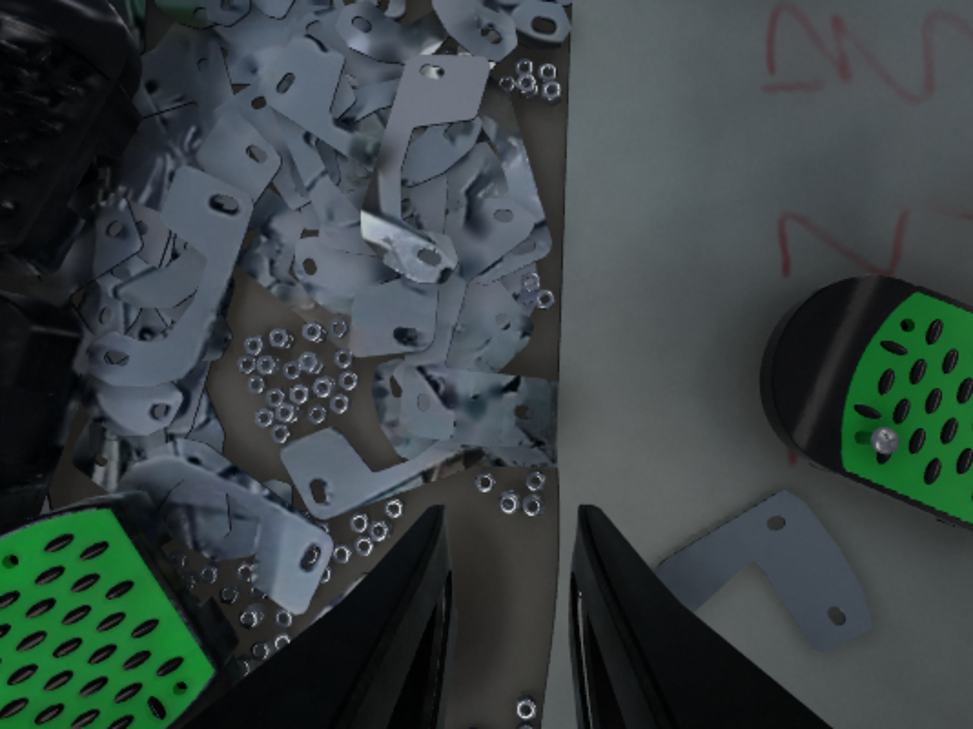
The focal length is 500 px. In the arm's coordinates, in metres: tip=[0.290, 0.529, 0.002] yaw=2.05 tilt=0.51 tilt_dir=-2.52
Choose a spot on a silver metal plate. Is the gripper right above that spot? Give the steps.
Silver metal plate: at (463, 73)
Where the gripper would land: (530, 466)
Gap right in the image ≈ -0.022 m
Gap up in the image ≈ 0.141 m
Image right, in the arm's axes = (cos(yaw), sin(yaw)) = (cos(2.05), sin(2.05)) = (-0.461, 0.887)
Image up, in the arm's axes = (-sin(yaw), cos(yaw)) = (-0.887, -0.461)
Move = gap right × image right + gap up × image up = -0.022 × (-0.461, 0.887) + 0.141 × (-0.887, -0.461) = (-0.115, -0.085) m
Goal = tip + move = (0.290, 0.529) + (-0.115, -0.085) = (0.175, 0.444) m
Distance to move = √((-0.115)² + (-0.085)²) = 0.143 m
Lined up (within 0.02 m)? 0.143 ≥ 0.02, so no
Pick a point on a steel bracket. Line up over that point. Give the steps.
Steel bracket: at (181, 208)
Where the gripper would land: (530, 466)
Gap right in the image ≈ -0.128 m
Gap up in the image ≈ 0.095 m
Image right, in the arm's axes = (cos(yaw), sin(yaw)) = (cos(2.05), sin(2.05)) = (-0.461, 0.887)
Image up, in the arm's axes = (-sin(yaw), cos(yaw)) = (-0.887, -0.461)
Move = gap right × image right + gap up × image up = -0.128 × (-0.461, 0.887) + 0.095 × (-0.887, -0.461) = (-0.025, -0.157) m
Goal = tip + move = (0.290, 0.529) + (-0.025, -0.157) = (0.265, 0.372) m
Distance to move = √((-0.025)² + (-0.157)²) = 0.159 m
Lined up to begin with (within 0.02 m)? 0.159 ≥ 0.02, so no
